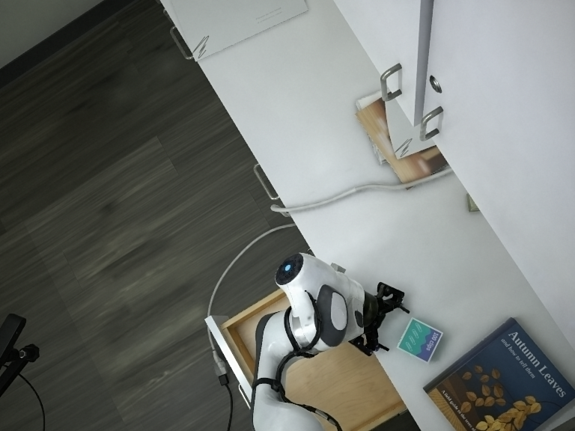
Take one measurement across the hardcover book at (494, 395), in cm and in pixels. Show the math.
Real size ≈ 23.6 cm
Opposite edges: (454, 428), (544, 355)
Size in the image = √((544 − 454)² + (428 − 355)²) = 116 px
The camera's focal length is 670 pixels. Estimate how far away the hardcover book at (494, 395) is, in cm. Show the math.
Depth = focal length × real size / size in the image = 670 × 23.6 / 116 = 136.3 cm
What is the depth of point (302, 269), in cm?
120.2
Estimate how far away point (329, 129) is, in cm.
155.7
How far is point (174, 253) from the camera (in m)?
2.486
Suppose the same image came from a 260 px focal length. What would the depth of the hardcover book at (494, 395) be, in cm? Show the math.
Depth = focal length × real size / size in the image = 260 × 23.6 / 116 = 52.9 cm
